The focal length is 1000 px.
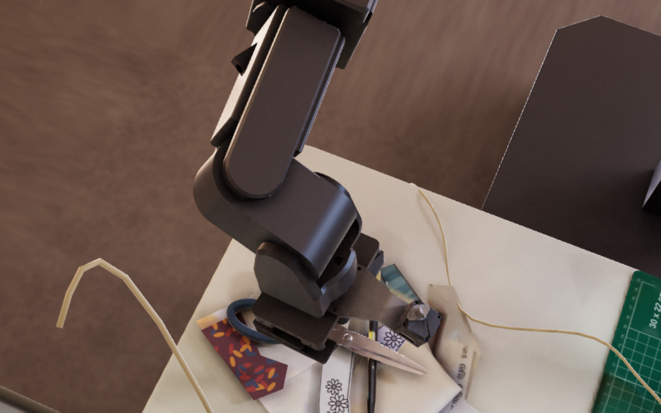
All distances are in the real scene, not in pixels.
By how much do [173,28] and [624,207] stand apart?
965 millimetres

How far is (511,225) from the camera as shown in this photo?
984mm

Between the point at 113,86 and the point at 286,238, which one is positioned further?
the point at 113,86

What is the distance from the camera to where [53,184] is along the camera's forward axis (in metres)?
1.85

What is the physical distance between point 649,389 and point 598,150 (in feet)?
2.91

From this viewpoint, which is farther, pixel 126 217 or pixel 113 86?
pixel 113 86

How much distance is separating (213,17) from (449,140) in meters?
0.55

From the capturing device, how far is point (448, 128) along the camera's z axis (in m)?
1.93

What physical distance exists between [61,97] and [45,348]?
1.673ft

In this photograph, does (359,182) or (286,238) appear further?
(359,182)

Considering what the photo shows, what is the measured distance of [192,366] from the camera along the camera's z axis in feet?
2.99

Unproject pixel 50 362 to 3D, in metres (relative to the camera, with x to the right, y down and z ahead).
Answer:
(-0.476, 0.264, 1.697)

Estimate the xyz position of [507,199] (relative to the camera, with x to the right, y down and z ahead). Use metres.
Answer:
(0.279, -0.011, 1.581)

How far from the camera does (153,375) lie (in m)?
1.69

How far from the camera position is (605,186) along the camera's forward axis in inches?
62.84

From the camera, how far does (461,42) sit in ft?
6.62

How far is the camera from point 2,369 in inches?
66.53
